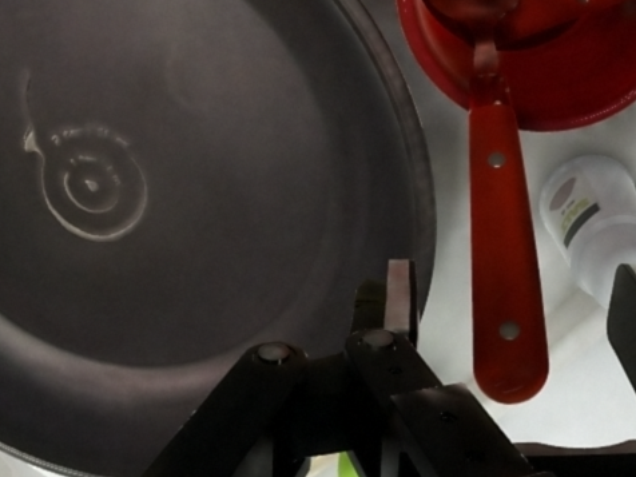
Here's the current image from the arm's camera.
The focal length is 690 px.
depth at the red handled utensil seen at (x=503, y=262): 6.6 inches.
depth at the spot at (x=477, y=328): 6.4 inches.
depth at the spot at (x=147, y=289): 13.4 inches.
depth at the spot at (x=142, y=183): 12.2 inches.
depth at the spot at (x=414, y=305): 5.5 inches.
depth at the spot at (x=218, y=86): 11.2 inches.
